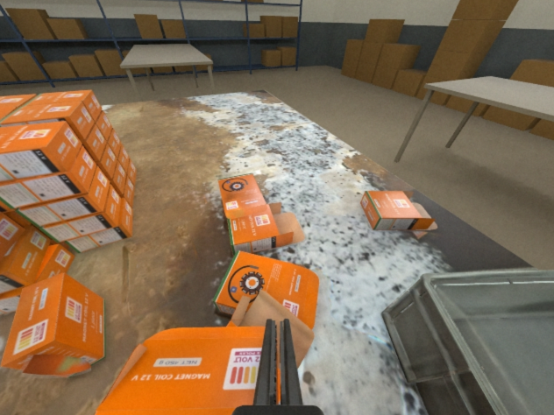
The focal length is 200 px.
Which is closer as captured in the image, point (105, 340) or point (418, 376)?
point (418, 376)

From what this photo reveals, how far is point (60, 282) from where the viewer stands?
0.29 metres

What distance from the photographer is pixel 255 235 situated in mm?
430

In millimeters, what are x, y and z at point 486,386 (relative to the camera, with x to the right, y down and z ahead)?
(192, 165, 179)

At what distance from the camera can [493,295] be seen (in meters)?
0.28

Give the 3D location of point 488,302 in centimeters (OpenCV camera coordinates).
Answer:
(32.7, 14.7, 30.0)

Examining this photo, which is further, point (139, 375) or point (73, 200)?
point (73, 200)

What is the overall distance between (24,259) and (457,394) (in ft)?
2.16

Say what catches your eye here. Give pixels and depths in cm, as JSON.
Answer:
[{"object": "orange box", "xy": [242, 198], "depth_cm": 51.4}]

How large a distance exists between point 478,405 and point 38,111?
80.5 centimetres

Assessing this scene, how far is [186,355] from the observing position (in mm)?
143

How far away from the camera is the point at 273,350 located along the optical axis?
113mm

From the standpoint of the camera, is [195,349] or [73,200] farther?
[73,200]

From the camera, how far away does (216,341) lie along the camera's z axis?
0.15 m

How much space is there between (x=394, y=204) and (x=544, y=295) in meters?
0.28

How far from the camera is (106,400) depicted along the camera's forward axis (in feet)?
0.39

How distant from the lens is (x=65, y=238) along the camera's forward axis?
40.7 centimetres

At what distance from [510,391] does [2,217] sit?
33.05 inches
